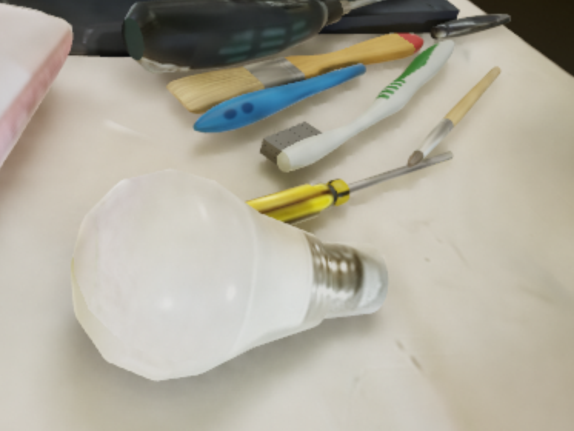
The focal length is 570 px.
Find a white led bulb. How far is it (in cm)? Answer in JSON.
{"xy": [217, 285], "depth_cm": 13.8}
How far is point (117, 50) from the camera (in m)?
0.278
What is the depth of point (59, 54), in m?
0.211
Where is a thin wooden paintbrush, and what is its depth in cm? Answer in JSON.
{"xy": [476, 91], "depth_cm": 31.1}
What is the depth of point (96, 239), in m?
0.139
